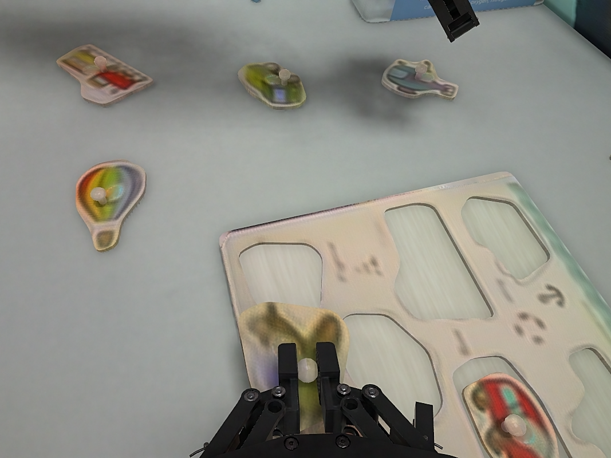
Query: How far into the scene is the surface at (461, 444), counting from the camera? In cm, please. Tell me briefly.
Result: The camera is separated from the surface at (461, 444) by 20.4 cm.
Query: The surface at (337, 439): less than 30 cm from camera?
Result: Yep.
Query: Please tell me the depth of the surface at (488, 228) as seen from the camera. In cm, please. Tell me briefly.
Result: From the viewpoint of this photo, the surface at (488, 228) is 27.6 cm away.
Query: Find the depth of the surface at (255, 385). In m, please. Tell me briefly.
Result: Relative to the camera, the surface at (255, 385) sits at a depth of 0.175 m.
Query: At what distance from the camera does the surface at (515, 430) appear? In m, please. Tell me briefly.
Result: The estimated depth of the surface at (515, 430) from the camera is 0.199 m.
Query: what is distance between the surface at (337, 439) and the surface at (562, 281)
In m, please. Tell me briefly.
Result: The distance from the surface at (337, 439) to the surface at (562, 281) is 0.201 m.
